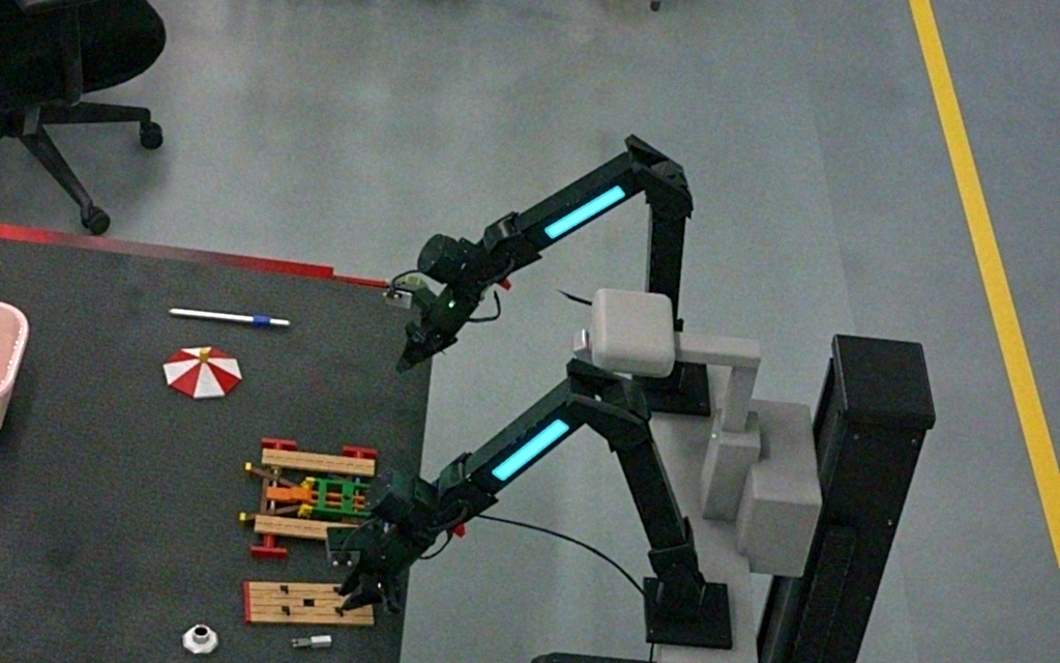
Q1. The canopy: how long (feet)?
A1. 0.4

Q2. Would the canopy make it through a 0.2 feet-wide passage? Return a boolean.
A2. False

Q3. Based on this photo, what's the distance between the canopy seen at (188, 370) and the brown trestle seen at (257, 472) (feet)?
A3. 0.8

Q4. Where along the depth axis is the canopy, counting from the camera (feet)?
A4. 12.1

